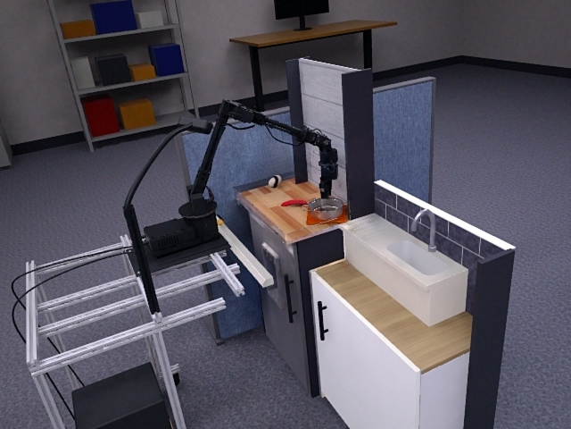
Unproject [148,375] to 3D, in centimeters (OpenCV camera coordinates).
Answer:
(-35.5, 41.8, 128.1)

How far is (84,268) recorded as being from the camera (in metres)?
2.530

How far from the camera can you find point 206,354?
1.855 m

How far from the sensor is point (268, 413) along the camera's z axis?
5.170 feet

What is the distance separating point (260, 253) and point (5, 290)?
1504 millimetres

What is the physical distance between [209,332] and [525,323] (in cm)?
120.5

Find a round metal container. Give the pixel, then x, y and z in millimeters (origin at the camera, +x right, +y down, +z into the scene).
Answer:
[335, 206], at (151, -25, 1476)

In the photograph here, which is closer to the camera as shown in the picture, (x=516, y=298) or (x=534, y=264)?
(x=516, y=298)

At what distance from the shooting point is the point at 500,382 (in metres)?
1.599

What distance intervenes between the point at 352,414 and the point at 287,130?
2.685ft

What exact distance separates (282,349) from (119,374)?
2.003ft

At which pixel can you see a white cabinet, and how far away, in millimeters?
[368,379], 1244 millimeters

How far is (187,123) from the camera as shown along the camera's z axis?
1108 millimetres

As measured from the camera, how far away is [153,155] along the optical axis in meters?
1.020

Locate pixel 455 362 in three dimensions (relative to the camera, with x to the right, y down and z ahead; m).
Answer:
(0.369, 0.320, 1.072)

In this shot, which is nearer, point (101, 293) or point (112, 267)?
point (101, 293)

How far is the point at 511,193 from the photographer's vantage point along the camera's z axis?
283.6 cm

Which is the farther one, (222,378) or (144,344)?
(144,344)

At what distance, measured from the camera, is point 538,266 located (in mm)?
2158
